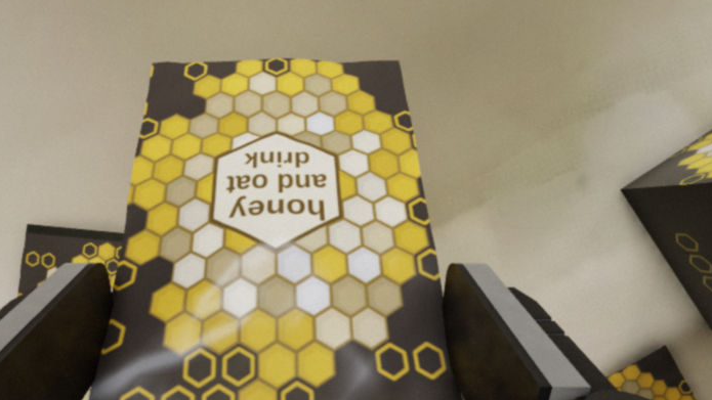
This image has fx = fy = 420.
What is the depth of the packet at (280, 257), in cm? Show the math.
Real size ≈ 7.5 cm
Edges: (117, 264), (436, 251)
Apparent size = √((436 − 117)² + (264 − 251)²) = 319 px
Distance from the camera = focal length × real size / apparent size = 420 × 7.5 / 319 = 9.9 cm
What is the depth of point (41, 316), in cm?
6.9
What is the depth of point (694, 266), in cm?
20.2
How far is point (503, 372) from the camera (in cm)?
6.5
